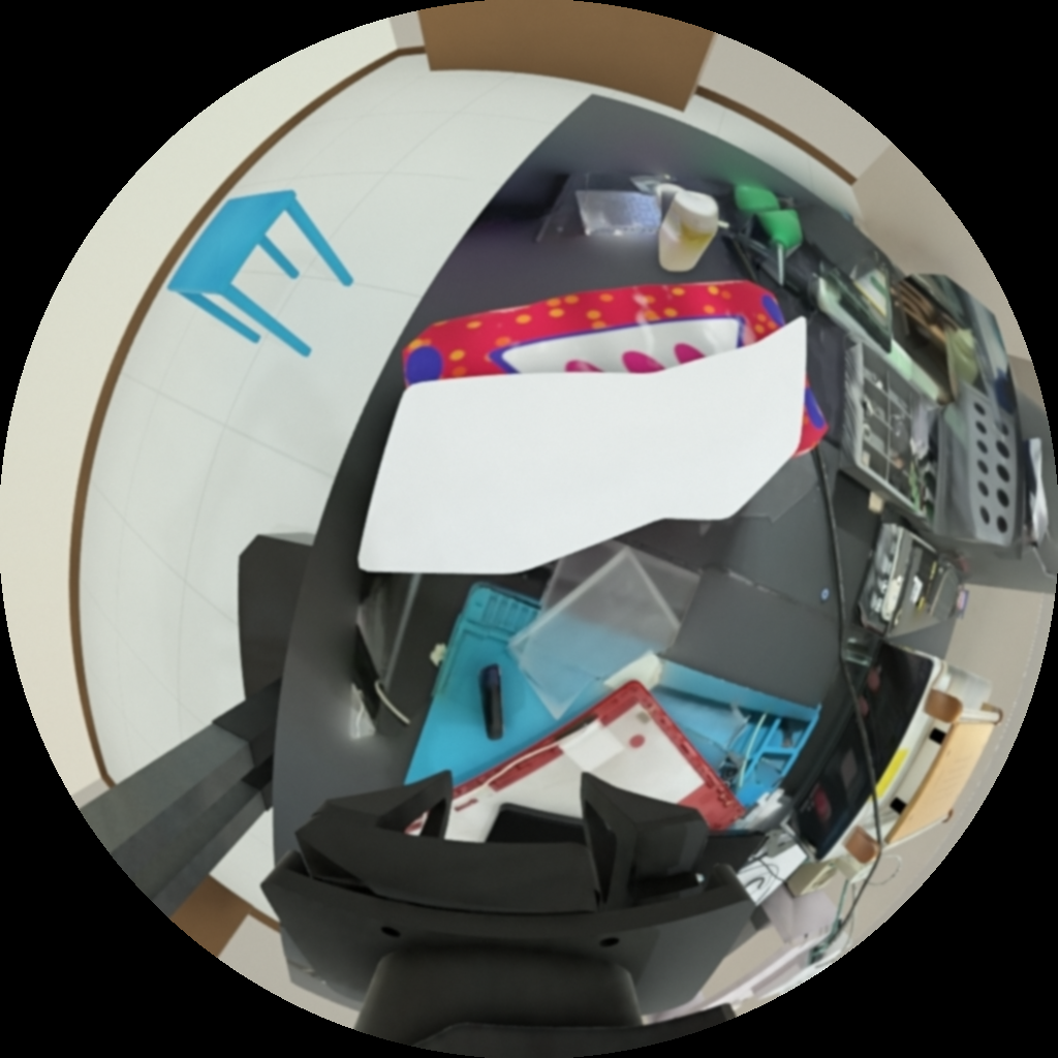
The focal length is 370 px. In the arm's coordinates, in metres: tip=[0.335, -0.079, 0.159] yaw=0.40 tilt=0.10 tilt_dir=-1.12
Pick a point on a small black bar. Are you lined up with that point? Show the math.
Small black bar: pixel (488, 686)
Where the gripper would land: (519, 708)
Offset right in the picture ≈ -0.018 m
Offset up in the picture ≈ 0.019 m
Picture right, in the arm's axes = (cos(yaw), sin(yaw)) = (cos(0.40), sin(0.40)) = (0.921, 0.389)
Picture up, in the arm's axes = (-sin(yaw), cos(yaw)) = (-0.389, 0.921)
Move = offset right × picture right + offset up × picture up = -0.018 × (0.921, 0.389) + 0.019 × (-0.389, 0.921) = (-0.024, 0.010) m
New position = tip + move = (0.335, -0.079) + (-0.024, 0.010) = (0.311, -0.069) m
Length of the move = √((-0.024)² + 0.010²) = 0.026 m
Lined up (within 0.02 m)? 0.026 ≥ 0.02, so no
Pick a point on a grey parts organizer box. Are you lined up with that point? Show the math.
Grey parts organizer box: pixel (880, 465)
Where the gripper would land: (519, 708)
Offset right in the picture ≈ 0.274 m
Offset up in the picture ≈ 0.160 m
Picture right, in the arm's axes = (cos(yaw), sin(yaw)) = (cos(0.40), sin(0.40)) = (0.921, 0.389)
Picture up, in the arm's axes = (-sin(yaw), cos(yaw)) = (-0.389, 0.921)
Move = offset right × picture right + offset up × picture up = 0.274 × (0.921, 0.389) + 0.160 × (-0.389, 0.921) = (0.190, 0.254) m
New position = tip + move = (0.335, -0.079) + (0.190, 0.254) = (0.525, 0.175) m
Length of the move = √(0.190² + 0.254²) = 0.317 m
Lined up (within 0.02 m)? 0.317 ≥ 0.02, so no
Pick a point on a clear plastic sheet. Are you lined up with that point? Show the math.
Clear plastic sheet: pixel (584, 616)
Where the gripper would land: (519, 708)
Offset right in the picture ≈ 0.037 m
Offset up in the picture ≈ 0.060 m
Picture right, in the arm's axes = (cos(yaw), sin(yaw)) = (cos(0.40), sin(0.40)) = (0.921, 0.389)
Picture up, in the arm's axes = (-sin(yaw), cos(yaw)) = (-0.389, 0.921)
Move = offset right × picture right + offset up × picture up = 0.037 × (0.921, 0.389) + 0.060 × (-0.389, 0.921) = (0.011, 0.070) m
New position = tip + move = (0.335, -0.079) + (0.011, 0.070) = (0.346, -0.009) m
Length of the move = √(0.011² + 0.070²) = 0.071 m
Lined up (within 0.02 m)? 0.071 ≥ 0.02, so no
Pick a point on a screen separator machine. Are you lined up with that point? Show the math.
Screen separator machine: pixel (897, 685)
Where the gripper would land: (519, 708)
Offset right in the picture ≈ 0.302 m
Offset up in the picture ≈ -0.013 m (measured in the arm's xy plane; from this camera angle, the point appears above the landing spot)
Picture right, in the arm's axes = (cos(yaw), sin(yaw)) = (cos(0.40), sin(0.40)) = (0.921, 0.389)
Picture up, in the arm's axes = (-sin(yaw), cos(yaw)) = (-0.389, 0.921)
Move = offset right × picture right + offset up × picture up = 0.302 × (0.921, 0.389) + (-0.013) × (-0.389, 0.921) = (0.283, 0.106) m
New position = tip + move = (0.335, -0.079) + (0.283, 0.106) = (0.618, 0.027) m
Length of the move = √(0.283² + 0.106²) = 0.302 m
Lined up (within 0.02 m)? 0.302 ≥ 0.02, so no
